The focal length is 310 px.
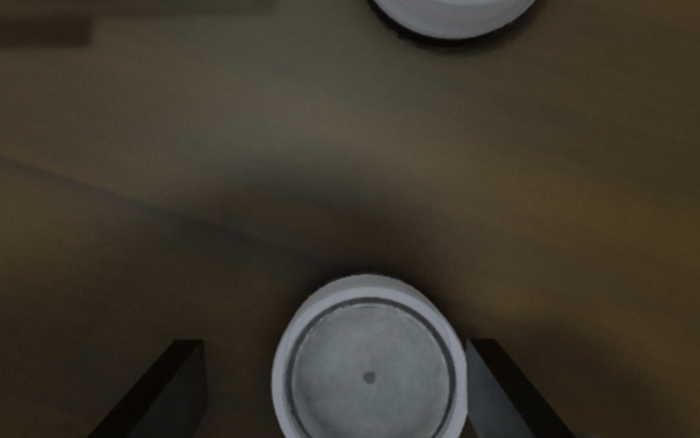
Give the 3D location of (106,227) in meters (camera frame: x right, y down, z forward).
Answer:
(-0.093, 0.003, 0.117)

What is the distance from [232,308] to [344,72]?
98 millimetres

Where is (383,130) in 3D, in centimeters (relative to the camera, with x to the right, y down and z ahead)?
(1.3, -3.4, 11.5)

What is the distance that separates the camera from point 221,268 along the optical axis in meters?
0.117

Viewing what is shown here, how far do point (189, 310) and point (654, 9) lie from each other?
0.208 m

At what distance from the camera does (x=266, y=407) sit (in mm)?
118

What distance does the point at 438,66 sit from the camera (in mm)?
115

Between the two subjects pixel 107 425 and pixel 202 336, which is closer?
pixel 107 425

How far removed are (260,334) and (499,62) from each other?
0.135m

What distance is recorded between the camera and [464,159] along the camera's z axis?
116 millimetres

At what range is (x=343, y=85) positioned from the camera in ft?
0.378

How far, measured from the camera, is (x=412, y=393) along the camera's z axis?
100mm

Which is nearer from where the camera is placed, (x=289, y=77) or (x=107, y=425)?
(x=107, y=425)

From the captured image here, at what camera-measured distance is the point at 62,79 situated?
11.6cm

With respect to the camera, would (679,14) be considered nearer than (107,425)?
No

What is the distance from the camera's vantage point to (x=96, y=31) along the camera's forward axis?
115 mm

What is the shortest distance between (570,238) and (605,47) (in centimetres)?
7.3

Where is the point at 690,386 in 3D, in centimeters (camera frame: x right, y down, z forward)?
(12.0, 5.9, 11.7)

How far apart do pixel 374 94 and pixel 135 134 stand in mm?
93

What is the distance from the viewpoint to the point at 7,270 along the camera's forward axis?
0.117 meters
